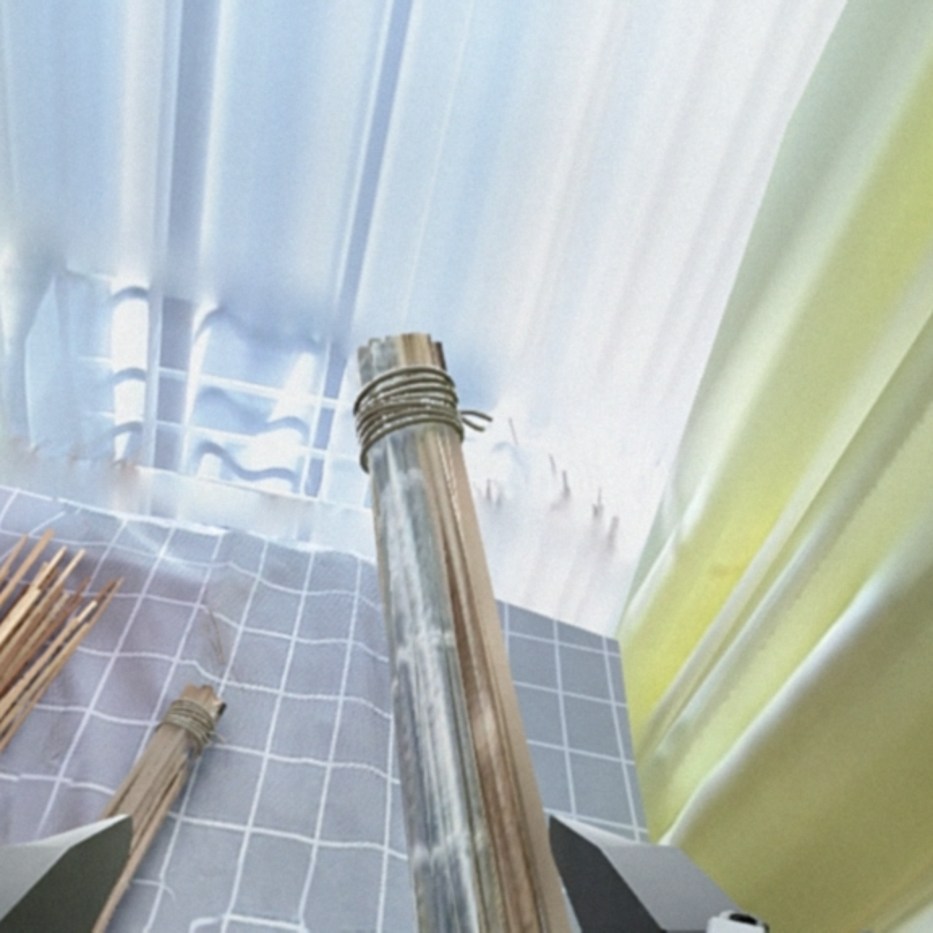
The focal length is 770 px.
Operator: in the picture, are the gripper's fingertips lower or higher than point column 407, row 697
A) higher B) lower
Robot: B
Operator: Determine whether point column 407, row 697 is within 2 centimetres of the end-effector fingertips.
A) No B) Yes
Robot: A
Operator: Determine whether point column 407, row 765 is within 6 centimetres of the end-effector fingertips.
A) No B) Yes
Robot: B
